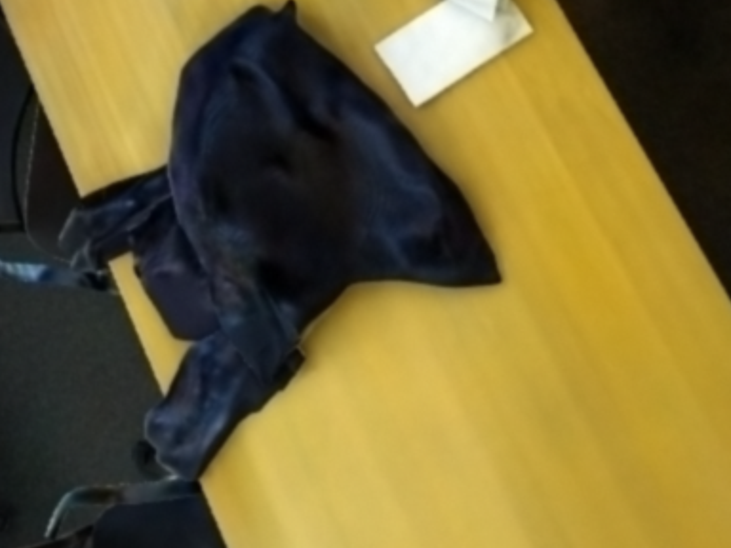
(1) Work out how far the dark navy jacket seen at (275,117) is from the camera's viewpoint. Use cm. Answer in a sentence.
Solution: The camera is 113.8 cm from the dark navy jacket seen at (275,117).
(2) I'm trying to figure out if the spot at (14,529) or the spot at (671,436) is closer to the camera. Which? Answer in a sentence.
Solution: The spot at (671,436) is in front.
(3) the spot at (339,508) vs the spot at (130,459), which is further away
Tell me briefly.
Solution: the spot at (130,459)
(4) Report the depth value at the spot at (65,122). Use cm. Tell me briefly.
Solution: Somewhere near 122.3 cm.
